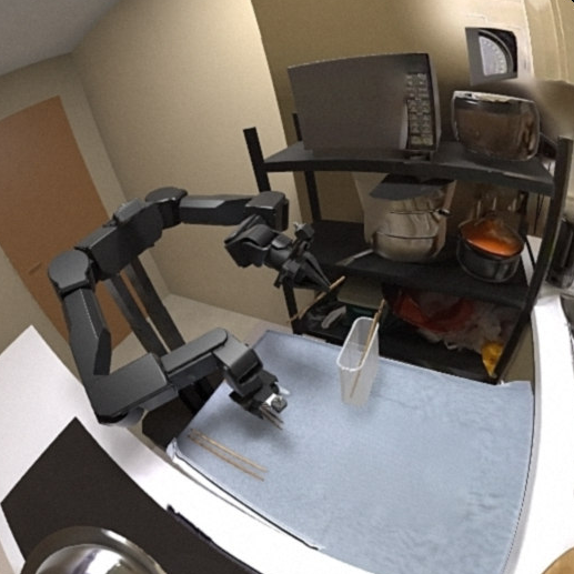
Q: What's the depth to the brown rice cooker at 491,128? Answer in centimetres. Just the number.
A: 55.1
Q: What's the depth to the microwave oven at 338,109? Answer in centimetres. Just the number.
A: 73.0
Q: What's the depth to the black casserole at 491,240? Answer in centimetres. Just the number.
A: 78.1
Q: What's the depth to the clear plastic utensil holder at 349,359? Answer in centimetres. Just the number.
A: 69.6
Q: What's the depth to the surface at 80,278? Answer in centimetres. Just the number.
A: 60.3
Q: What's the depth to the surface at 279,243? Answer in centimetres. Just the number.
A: 59.7
